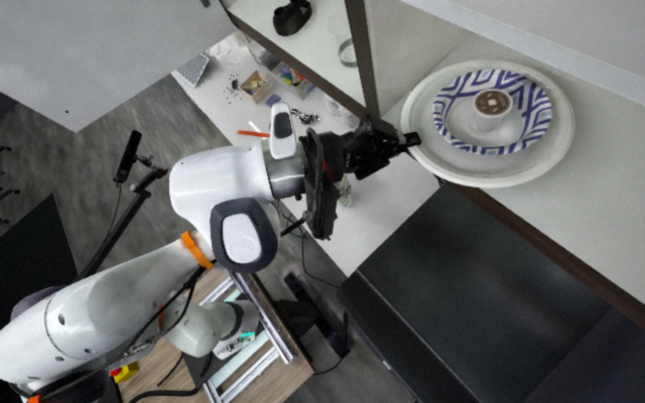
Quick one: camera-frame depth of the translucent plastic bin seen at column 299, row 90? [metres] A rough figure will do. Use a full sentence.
The translucent plastic bin seen at column 299, row 90 lies at roughly 1.40 m from the camera.
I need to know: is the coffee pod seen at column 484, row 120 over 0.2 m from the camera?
Yes.
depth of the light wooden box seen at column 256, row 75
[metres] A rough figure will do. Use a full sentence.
The z-distance from the camera to the light wooden box seen at column 256, row 75 is 1.59 m.
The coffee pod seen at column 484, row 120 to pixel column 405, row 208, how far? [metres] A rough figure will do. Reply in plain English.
Straight-line distance, the coffee pod seen at column 484, row 120 to pixel column 405, row 208: 0.75 m.
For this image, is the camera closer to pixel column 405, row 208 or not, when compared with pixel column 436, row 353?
No.
